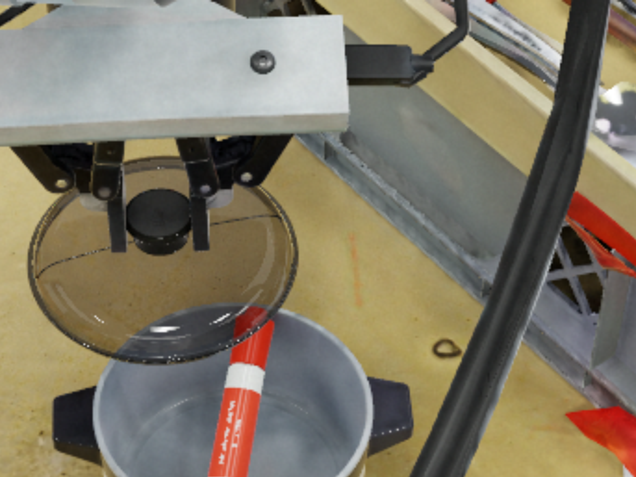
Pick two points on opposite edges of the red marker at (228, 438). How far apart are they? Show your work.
True size ≈ 1.7 cm
Edges: (215, 436), (251, 443)
Size in the image = √((251 - 215)² + (443 - 436)²) = 37 px
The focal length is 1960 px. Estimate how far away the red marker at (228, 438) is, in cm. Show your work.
Distance = focal length × true size / size in the image = 1960 × 1.7 / 37 = 90.1 cm
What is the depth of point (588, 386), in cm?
95.1
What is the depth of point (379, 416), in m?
0.87
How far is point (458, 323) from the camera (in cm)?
98.5
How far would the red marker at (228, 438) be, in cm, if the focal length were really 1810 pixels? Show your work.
Distance = focal length × true size / size in the image = 1810 × 1.7 / 37 = 83.2 cm
